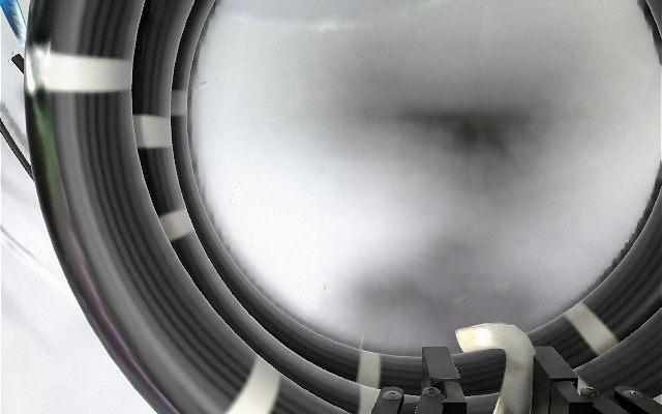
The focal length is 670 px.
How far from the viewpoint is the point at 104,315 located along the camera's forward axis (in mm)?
222

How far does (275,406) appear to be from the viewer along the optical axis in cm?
23.4

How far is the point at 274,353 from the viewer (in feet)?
0.93

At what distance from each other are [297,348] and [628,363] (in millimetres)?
150

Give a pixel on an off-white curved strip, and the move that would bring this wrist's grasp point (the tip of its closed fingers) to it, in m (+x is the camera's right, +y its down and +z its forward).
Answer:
(519, 395), offset (0.008, 0.003, -0.005)

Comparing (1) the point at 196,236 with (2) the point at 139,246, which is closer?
(2) the point at 139,246

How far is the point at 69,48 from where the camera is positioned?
213 millimetres

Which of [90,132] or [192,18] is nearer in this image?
[90,132]

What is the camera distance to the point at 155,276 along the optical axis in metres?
0.23

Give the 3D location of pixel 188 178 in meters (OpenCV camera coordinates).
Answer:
(-0.071, -0.014, 0.331)

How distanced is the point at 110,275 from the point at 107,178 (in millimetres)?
32

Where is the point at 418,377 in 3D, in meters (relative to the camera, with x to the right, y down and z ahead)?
(0.043, 0.084, 0.331)

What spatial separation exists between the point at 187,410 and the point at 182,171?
0.443ft

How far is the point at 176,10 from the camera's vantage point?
0.27 m

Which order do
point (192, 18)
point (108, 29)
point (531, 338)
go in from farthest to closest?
point (531, 338), point (192, 18), point (108, 29)

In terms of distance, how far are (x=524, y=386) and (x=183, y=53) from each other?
0.22 m

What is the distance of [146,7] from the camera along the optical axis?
0.827ft

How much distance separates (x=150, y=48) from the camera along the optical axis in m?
0.26
